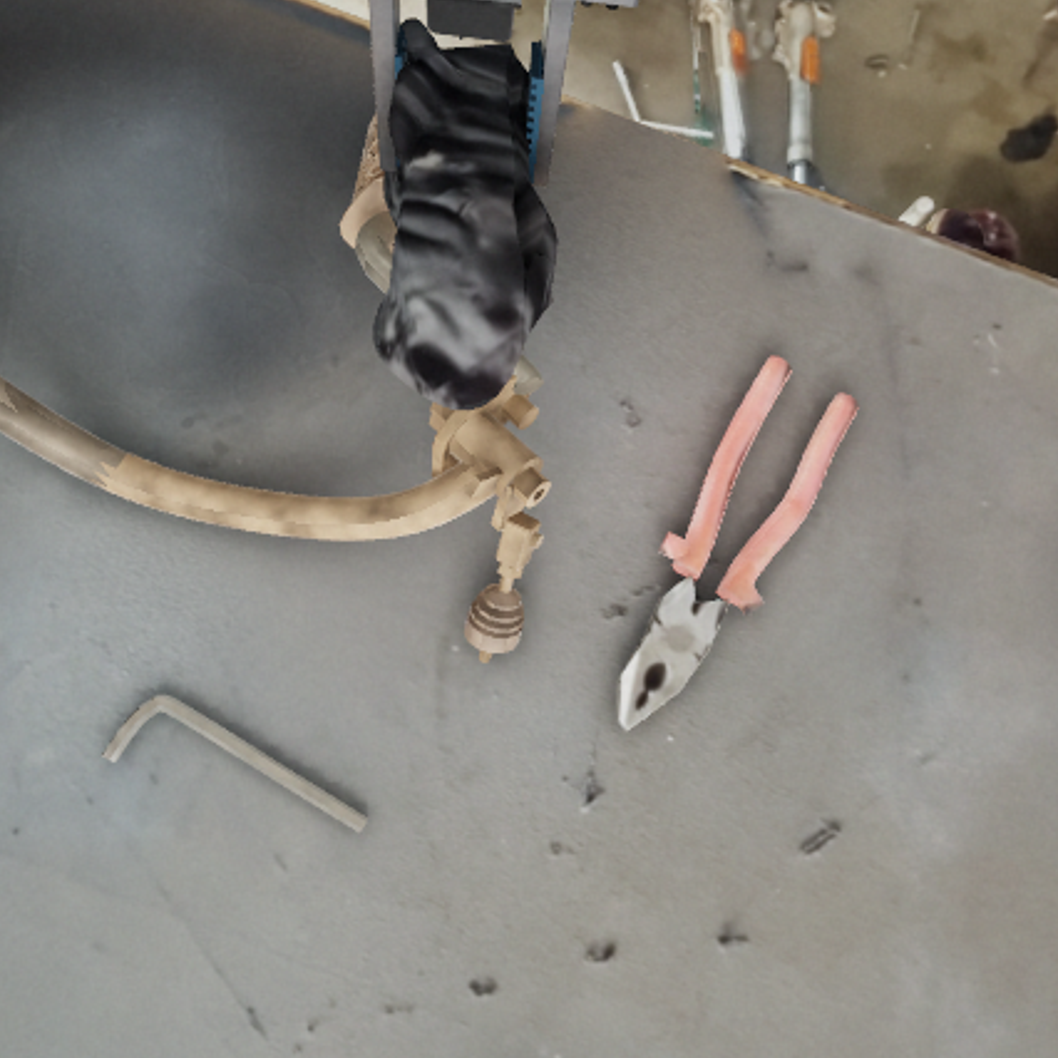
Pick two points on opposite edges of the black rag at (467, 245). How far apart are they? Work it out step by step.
Actual size: about 12.8 cm
Opposite edges: (457, 409), (481, 44)
Apparent size = sqrt((481 - 457)^2 + (409 - 44)^2) = 366 px
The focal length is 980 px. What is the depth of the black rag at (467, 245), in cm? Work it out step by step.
Depth = focal length * actual size / apparent size = 980 * 12.8 / 366 = 34.3 cm
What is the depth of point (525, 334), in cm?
31.6
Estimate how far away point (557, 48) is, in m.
0.314
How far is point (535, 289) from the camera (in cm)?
31.8
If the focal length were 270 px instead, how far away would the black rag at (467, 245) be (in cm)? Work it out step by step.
Depth = focal length * actual size / apparent size = 270 * 12.8 / 366 = 9.4 cm
